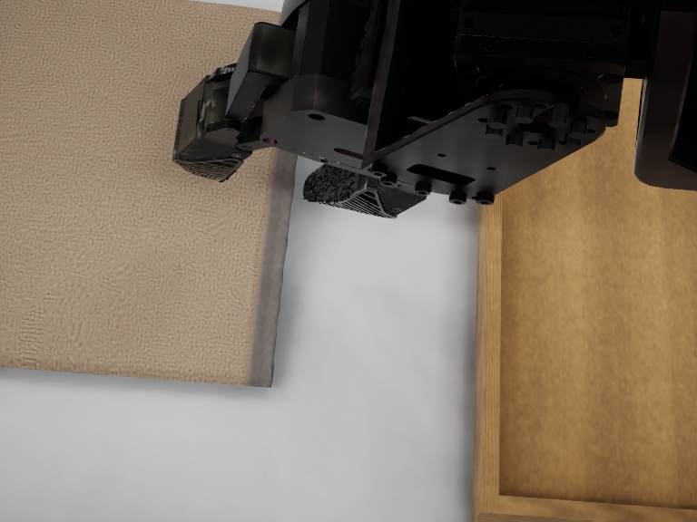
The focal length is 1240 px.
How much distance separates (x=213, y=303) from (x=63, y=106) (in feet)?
0.41

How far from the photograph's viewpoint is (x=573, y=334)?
1.918ft

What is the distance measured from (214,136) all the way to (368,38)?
0.345ft

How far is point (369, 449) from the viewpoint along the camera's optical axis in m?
0.56

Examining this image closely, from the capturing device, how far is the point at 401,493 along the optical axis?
0.56m

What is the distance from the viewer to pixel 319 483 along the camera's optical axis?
0.56 m

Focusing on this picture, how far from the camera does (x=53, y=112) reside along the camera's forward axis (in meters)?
0.60

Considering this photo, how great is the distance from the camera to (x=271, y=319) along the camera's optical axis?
22.57 inches

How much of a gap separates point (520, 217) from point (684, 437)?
13.1 centimetres

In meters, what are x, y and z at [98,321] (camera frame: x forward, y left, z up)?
(0.569, 0.115, -0.028)

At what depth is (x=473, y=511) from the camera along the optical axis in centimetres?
55.0

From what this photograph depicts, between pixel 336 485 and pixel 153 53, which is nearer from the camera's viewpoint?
pixel 336 485

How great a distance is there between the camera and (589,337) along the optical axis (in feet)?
1.92

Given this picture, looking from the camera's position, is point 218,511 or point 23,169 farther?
point 23,169

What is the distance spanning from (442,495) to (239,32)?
0.828 feet

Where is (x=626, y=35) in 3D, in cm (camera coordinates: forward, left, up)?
(30.3, -6.8, 5.5)
